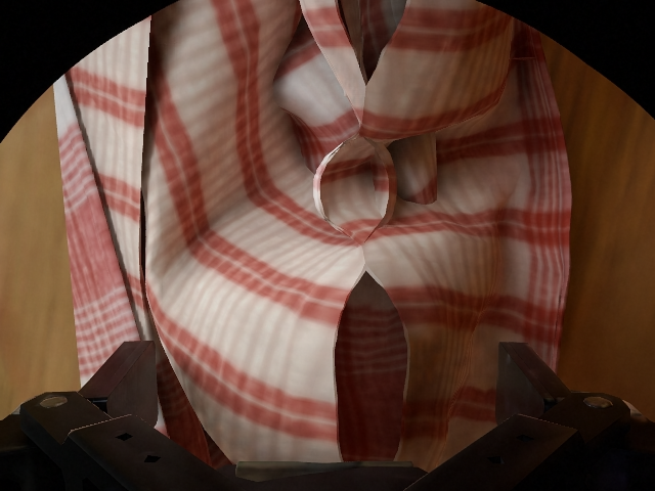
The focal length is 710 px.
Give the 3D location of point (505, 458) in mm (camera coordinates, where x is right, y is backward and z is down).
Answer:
(25, -102, 31)

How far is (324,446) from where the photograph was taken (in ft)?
0.531

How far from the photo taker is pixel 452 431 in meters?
0.211

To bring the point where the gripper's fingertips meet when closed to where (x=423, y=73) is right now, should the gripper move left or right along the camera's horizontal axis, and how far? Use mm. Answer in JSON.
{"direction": "right", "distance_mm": 22}

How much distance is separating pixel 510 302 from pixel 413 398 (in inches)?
2.79

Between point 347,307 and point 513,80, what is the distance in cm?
8.7

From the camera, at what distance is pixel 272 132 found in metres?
0.207

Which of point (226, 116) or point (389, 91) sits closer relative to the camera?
point (389, 91)

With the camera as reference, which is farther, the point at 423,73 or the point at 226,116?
the point at 226,116

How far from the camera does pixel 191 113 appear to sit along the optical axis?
17.7cm

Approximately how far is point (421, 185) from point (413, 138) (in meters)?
0.013

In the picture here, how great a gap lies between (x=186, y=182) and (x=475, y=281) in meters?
0.079

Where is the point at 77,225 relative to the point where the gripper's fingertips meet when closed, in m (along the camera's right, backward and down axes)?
(-0.070, -0.010, -0.037)

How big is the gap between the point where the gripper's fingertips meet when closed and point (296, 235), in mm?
35

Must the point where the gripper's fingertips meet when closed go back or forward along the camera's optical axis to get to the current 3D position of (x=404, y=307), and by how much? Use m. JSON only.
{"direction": "back", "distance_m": 0.030}

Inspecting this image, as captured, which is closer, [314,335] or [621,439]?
[621,439]

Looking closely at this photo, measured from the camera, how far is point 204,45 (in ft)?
0.570

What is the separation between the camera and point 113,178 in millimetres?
186

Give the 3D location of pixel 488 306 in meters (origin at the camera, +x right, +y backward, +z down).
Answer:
(0.048, -0.213, 0.018)

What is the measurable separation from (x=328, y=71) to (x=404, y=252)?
56 millimetres

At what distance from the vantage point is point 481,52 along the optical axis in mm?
169

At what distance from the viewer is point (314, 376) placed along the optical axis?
15.9cm

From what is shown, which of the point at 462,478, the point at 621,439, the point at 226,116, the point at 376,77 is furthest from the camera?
the point at 226,116

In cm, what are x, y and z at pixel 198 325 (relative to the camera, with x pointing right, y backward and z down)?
(-3.2, -17.6, 2.0)

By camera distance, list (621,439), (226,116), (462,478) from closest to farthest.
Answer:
(462,478), (621,439), (226,116)

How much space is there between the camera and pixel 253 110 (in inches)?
7.56

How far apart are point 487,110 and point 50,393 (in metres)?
0.135
